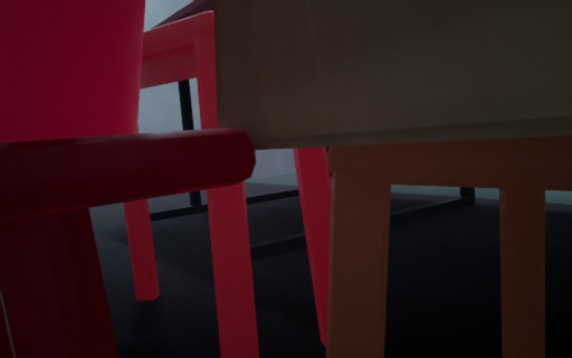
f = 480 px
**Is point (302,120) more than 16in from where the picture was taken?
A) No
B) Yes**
A

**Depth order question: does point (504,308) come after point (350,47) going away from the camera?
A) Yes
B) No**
A

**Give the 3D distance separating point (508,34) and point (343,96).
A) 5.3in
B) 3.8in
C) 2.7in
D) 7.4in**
B

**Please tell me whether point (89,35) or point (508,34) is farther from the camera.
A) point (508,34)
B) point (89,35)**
B

